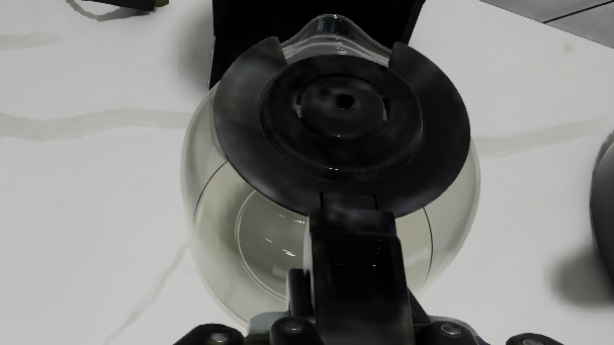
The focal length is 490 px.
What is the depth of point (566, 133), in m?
0.380
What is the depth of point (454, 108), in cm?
18.3
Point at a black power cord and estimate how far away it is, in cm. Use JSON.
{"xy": [145, 0], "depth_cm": 41.9}
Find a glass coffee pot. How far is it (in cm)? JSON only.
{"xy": [323, 189], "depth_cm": 16.3}
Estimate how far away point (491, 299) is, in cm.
30.4
